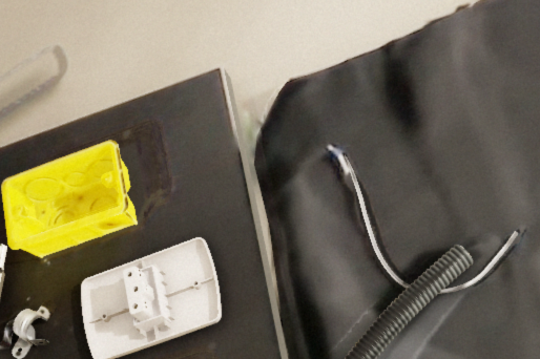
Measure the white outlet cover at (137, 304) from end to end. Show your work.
Physical size ≈ 12.1 cm
Endpoints: (84, 324), (217, 276)
Apparent size = √((217 − 84)² + (324 − 276)²) = 141 px
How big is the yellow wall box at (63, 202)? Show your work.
Physical size ≈ 11.1 cm
Endpoints: (5, 223), (129, 180)
Apparent size = √((129 − 5)² + (223 − 180)²) = 131 px
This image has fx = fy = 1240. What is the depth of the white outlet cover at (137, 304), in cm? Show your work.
Distance from the camera = focal length × physical size / apparent size = 1240 × 12.1 / 141 = 106.4 cm
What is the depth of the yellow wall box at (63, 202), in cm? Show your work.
Distance from the camera = focal length × physical size / apparent size = 1240 × 11.1 / 131 = 105.1 cm
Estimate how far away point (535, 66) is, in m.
1.001
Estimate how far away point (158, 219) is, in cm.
105.1
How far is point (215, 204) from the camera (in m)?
1.036
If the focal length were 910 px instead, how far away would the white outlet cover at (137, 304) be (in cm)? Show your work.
Distance from the camera = focal length × physical size / apparent size = 910 × 12.1 / 141 = 78.1 cm
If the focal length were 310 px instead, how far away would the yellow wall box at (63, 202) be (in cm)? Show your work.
Distance from the camera = focal length × physical size / apparent size = 310 × 11.1 / 131 = 26.3 cm
